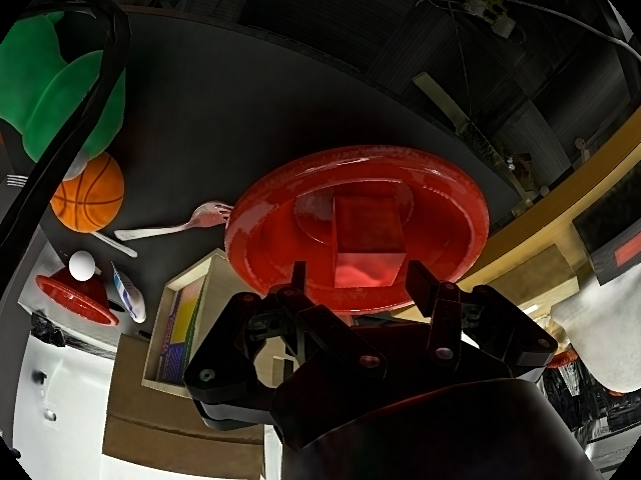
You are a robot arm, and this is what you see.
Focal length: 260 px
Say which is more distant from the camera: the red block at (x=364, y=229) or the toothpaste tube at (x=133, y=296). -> toothpaste tube
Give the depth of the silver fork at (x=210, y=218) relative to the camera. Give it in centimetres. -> 20.0
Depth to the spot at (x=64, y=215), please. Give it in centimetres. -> 10.8
